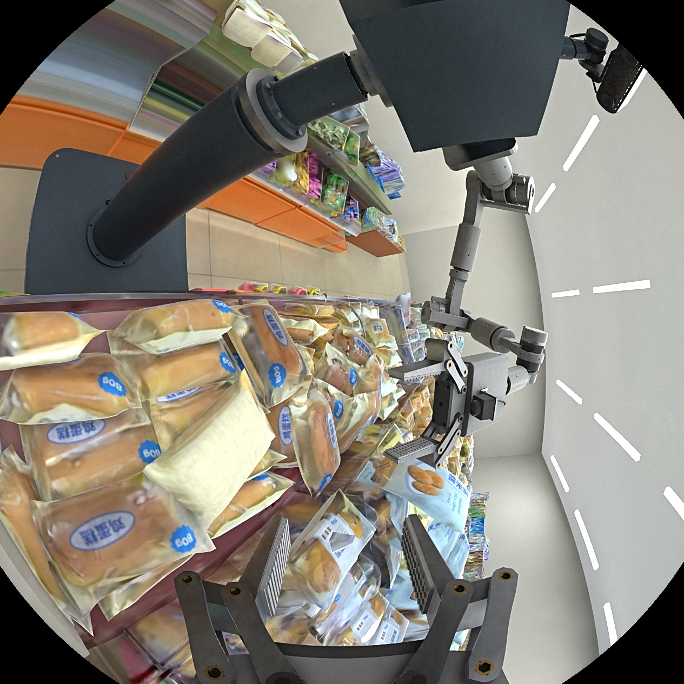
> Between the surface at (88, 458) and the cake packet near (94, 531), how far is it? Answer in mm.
64 millimetres.
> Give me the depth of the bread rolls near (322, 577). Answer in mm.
227 millimetres.
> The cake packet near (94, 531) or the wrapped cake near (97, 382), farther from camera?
The wrapped cake.
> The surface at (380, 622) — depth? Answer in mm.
283 millimetres.
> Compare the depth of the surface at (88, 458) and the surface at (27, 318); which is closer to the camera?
The surface at (27, 318).
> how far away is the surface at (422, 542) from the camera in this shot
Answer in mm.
105 millimetres.
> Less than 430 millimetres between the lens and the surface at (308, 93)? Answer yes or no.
Yes.
